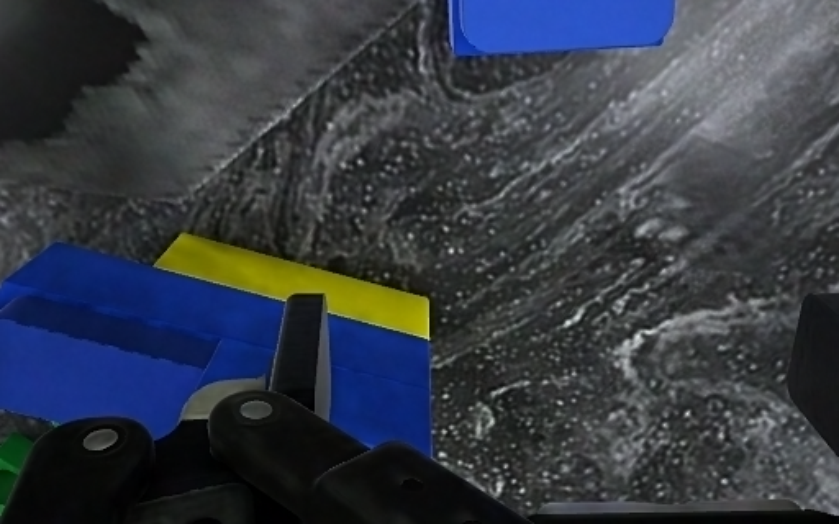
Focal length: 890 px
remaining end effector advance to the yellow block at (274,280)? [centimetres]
12.4 cm or so.
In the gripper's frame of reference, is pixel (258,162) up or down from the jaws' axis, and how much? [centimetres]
Move 1.2 cm down.
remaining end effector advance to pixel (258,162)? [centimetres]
15.1 cm or so.
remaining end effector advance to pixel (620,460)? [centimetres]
13.8 cm or so.
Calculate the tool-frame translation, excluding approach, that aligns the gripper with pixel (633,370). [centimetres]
Move 6.3 cm right and 9.4 cm down.
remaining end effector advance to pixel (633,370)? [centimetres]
14.0 cm or so.
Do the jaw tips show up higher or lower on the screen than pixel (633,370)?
In the frame, the jaw tips appear higher than pixel (633,370).
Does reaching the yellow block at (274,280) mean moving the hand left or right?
Hmm, left.
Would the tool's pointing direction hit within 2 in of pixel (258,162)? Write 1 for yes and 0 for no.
0
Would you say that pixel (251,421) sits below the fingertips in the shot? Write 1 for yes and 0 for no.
1.
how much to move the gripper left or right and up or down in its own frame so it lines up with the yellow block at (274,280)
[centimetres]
Shift 7.1 cm left and 4.6 cm down.
